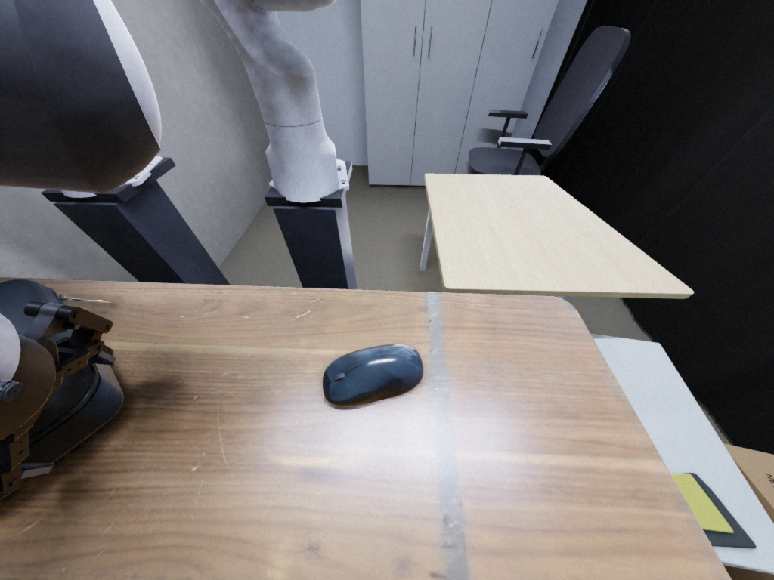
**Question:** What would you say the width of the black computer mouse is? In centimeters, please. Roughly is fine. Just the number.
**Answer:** 6

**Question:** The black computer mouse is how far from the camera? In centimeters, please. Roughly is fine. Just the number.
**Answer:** 26

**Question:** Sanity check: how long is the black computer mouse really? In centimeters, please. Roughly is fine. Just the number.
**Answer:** 12

